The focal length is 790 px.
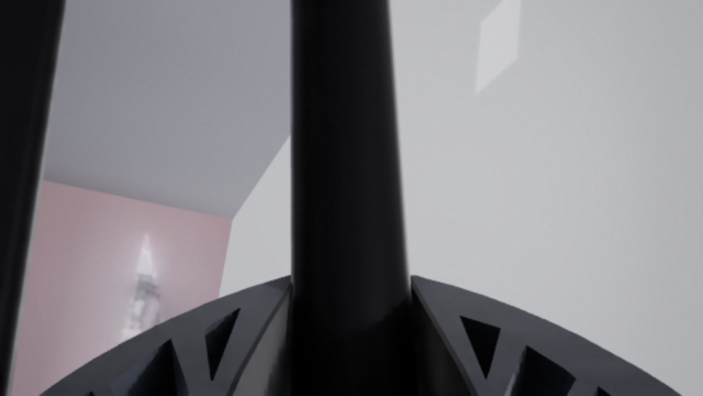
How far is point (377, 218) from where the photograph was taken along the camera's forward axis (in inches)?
4.27

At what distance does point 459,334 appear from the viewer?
9.2cm

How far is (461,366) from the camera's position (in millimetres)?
82

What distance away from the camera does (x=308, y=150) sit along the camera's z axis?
115mm

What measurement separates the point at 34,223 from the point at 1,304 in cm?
1.4

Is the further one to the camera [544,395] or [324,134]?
[324,134]

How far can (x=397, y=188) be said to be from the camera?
11.4 centimetres

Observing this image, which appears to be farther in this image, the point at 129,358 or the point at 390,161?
the point at 390,161

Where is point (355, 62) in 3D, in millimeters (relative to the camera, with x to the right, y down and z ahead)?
(1, -20, 119)

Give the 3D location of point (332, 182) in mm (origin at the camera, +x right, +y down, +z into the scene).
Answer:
(-3, -2, 110)

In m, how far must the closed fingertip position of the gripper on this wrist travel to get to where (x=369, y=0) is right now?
0.053

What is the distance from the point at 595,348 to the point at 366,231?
34 millimetres

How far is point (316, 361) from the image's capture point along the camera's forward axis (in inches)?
3.96

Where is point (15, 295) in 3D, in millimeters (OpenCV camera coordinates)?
(-41, 12, 96)

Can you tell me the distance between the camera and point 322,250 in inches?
4.20

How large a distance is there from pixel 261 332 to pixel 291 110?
0.043m

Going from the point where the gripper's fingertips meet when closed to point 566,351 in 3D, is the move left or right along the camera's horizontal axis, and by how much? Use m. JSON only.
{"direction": "right", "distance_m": 0.023}

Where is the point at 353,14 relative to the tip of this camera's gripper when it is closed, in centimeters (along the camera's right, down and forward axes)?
(0.0, -5.0, 0.1)

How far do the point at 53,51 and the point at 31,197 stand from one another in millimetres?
23

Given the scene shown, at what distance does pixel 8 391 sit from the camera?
0.094m

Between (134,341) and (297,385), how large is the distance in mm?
22

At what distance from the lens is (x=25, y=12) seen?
11.1cm

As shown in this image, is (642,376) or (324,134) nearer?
(642,376)
